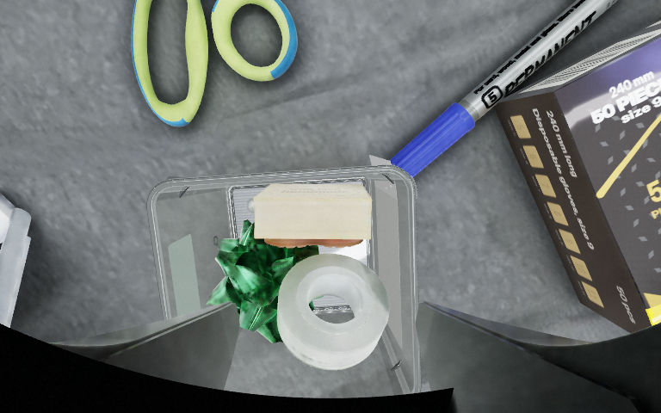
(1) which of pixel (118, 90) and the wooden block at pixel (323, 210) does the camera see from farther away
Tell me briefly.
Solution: Pixel (118, 90).
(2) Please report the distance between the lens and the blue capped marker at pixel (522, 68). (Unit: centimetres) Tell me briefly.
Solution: About 20.2 cm from the camera.
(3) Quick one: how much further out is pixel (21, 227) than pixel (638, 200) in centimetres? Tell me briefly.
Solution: Depth difference is 4.8 cm.
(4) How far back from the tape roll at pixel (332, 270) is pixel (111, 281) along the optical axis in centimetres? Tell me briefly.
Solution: Just about 3.8 cm.
